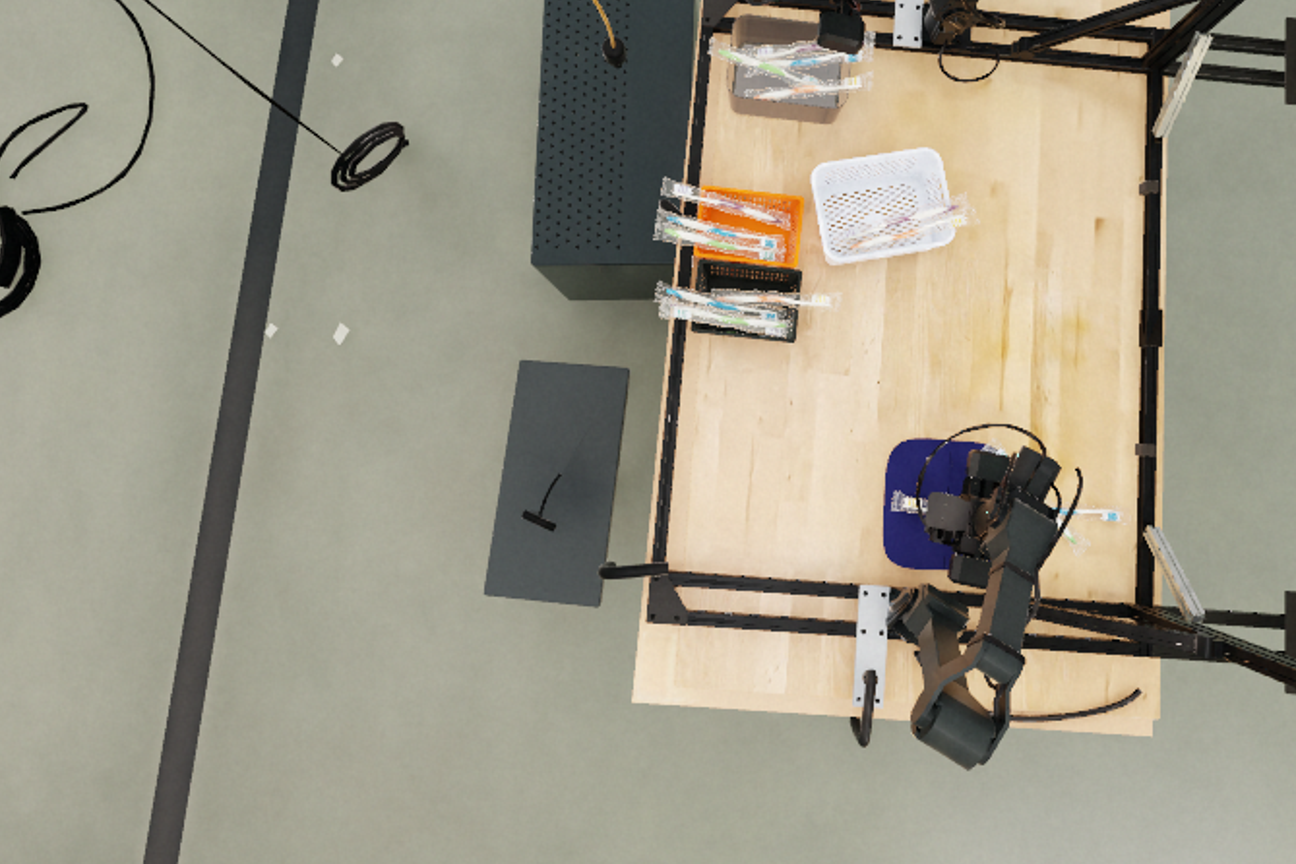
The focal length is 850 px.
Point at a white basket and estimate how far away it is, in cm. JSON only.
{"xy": [923, 157], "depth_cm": 130.3}
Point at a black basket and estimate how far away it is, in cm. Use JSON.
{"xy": [795, 277], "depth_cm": 129.9}
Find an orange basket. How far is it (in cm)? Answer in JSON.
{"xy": [737, 221], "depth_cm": 134.2}
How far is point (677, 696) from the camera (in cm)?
125.4
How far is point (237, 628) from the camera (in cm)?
194.0
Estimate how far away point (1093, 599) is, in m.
1.300
